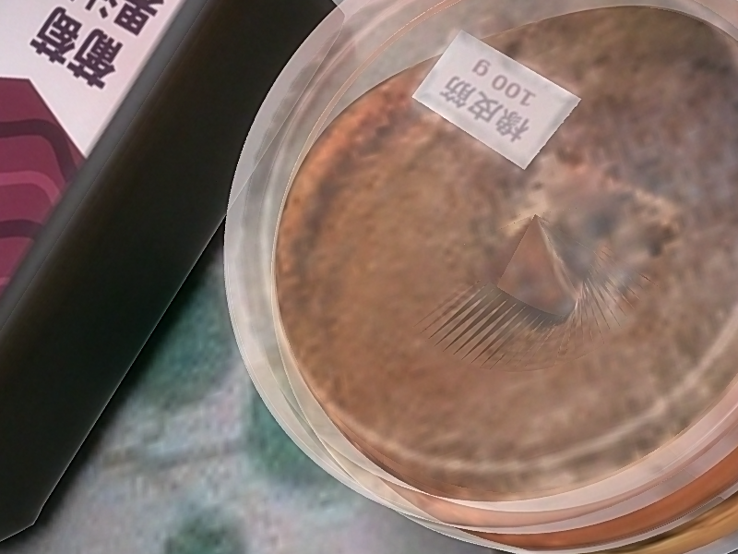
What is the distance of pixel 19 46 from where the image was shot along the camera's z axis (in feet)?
0.771

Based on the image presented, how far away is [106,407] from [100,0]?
0.275 ft

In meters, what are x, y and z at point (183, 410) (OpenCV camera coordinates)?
(-0.038, 0.027, 0.251)

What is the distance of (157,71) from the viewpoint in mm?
222

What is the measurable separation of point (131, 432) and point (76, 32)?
8.1cm

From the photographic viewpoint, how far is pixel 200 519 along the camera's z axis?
0.794ft

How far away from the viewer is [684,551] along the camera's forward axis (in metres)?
0.178

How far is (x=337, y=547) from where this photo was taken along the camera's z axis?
22.8 centimetres

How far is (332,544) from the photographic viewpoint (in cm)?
22.9

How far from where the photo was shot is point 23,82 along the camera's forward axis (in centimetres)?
23.2

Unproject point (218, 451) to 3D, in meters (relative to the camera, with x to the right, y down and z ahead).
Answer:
(-0.030, 0.034, 0.245)

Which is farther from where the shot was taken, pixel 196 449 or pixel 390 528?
pixel 196 449

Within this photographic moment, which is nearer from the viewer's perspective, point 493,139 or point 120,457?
point 493,139

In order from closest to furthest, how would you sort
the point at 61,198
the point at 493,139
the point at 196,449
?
1. the point at 493,139
2. the point at 61,198
3. the point at 196,449

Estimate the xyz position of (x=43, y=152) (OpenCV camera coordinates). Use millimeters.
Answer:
(-59, -22, 225)

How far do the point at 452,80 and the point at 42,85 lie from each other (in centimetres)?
9.7

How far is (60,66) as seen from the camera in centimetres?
22.9

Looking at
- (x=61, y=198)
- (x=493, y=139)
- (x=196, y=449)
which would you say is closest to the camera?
(x=493, y=139)

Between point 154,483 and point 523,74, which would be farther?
point 154,483

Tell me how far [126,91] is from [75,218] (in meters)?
0.024

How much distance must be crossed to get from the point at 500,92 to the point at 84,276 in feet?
0.321

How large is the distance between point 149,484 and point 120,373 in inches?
0.91

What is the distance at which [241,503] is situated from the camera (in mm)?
240
